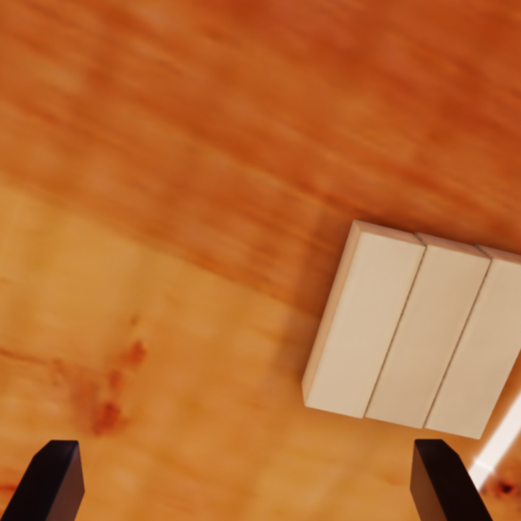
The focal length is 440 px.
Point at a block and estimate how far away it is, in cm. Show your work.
Pixel: (368, 303)
Edge pixels: (332, 411), (391, 228)
Span in pixels = √((391 - 332)² + (411 - 228)²) = 192 px
Actual span ≈ 7.6 cm
Distance = focal length · actual span / span in pixels = 440 · 7.6 / 192 = 17.4 cm
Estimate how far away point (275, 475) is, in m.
0.200
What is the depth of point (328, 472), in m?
0.199
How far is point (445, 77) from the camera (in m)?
0.155
